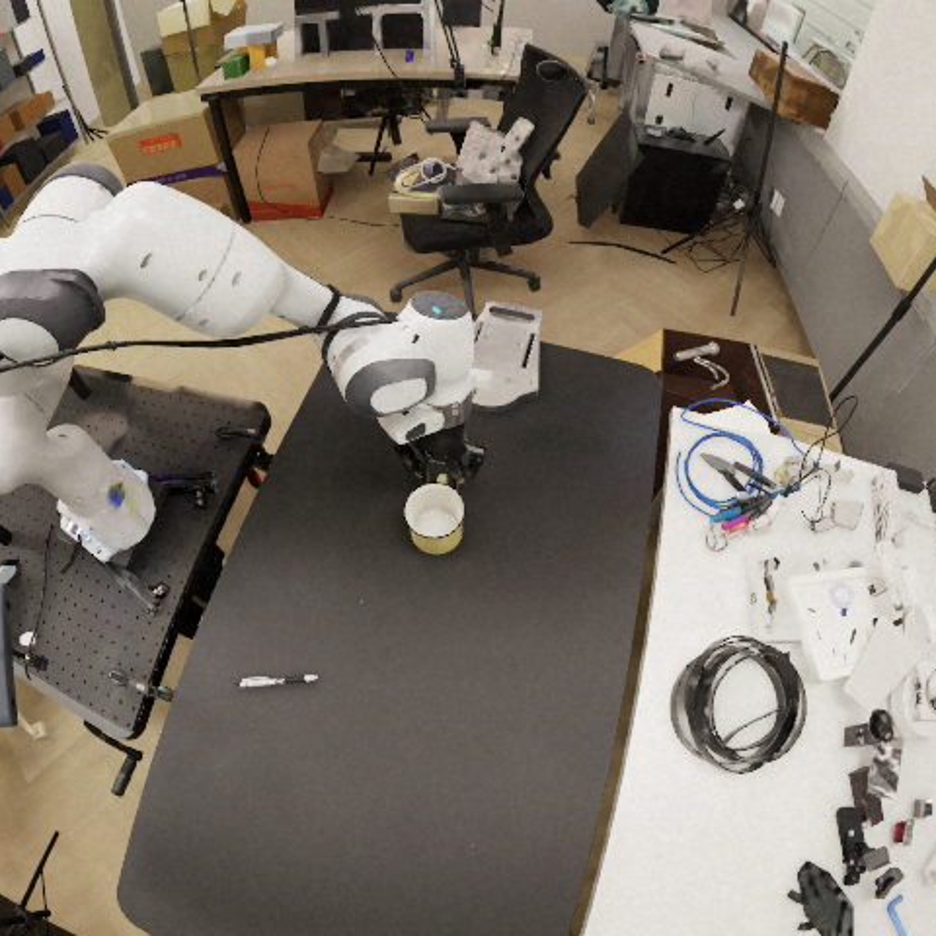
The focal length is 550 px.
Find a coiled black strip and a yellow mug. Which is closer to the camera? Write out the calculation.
Coiled black strip: at (702, 732), depth ≈ 71.3 cm
Yellow mug: at (435, 511), depth ≈ 92.8 cm
Compare the depths: 71.3 < 92.8
Closer to the camera: coiled black strip
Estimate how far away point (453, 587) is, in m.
0.869
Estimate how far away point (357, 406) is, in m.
0.629
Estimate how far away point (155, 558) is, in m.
0.852
